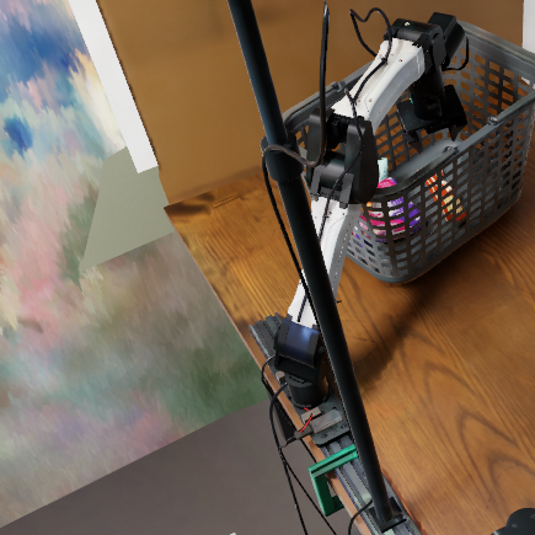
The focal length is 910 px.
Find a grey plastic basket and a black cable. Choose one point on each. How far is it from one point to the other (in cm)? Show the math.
Grey plastic basket: pixel (492, 176), depth ≈ 175.0 cm
Black cable: pixel (263, 165), depth ≈ 81.3 cm
Gap in the image plane ≈ 40.4 cm
Depth gap = 175.0 − 81.3 = 93.7 cm
Total distance = √(gap in the image plane² + depth gap²) = √(40.4² + 93.7²) = 102.0 cm
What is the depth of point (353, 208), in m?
1.33
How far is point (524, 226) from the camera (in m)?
1.69
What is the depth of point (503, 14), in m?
1.84
